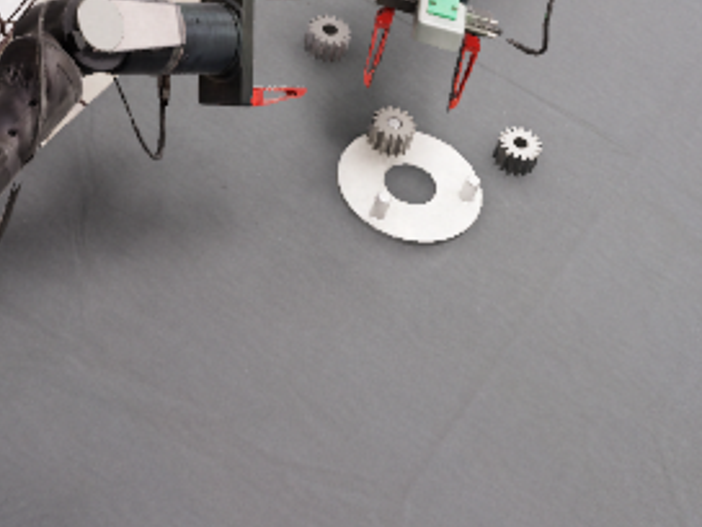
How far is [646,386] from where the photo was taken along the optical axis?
1707mm

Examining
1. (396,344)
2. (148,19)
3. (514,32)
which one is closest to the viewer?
(148,19)

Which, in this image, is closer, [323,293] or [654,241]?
[323,293]

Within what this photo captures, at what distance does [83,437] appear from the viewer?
5.068ft

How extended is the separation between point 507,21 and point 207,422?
2.005 feet

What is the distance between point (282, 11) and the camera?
190.5 centimetres

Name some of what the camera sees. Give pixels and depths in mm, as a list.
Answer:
- silver carrier plate (429, 220): 1762 mm

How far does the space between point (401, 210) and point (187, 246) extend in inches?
8.03

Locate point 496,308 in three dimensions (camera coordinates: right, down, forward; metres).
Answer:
(0.131, 0.041, 1.725)

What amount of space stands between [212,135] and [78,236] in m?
0.18

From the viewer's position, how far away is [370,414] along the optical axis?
162.0 centimetres

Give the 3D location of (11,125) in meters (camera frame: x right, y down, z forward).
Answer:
(-0.237, -0.097, 1.370)

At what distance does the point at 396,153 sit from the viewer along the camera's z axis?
70.83 inches

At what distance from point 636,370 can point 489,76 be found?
366mm

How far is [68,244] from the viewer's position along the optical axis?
1662 millimetres

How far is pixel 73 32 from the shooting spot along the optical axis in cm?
140.3

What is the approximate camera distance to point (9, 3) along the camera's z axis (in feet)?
10.14

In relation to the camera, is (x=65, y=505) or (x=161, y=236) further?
(x=161, y=236)
